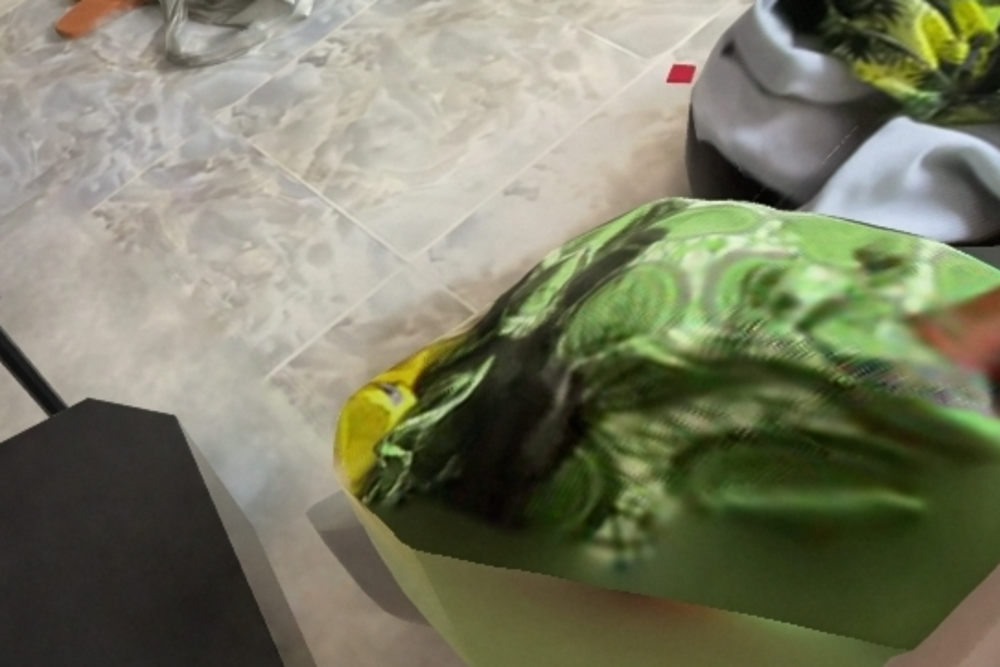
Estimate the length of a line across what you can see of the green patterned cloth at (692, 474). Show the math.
Actual size: about 40.4 cm
Endpoints: (462, 658), (968, 255)
Size in pixels = sqrt((968 - 462)^2 + (658 - 255)^2) = 647 px
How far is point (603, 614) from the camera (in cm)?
59.9
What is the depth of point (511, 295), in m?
0.773
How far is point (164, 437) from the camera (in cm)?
87.7
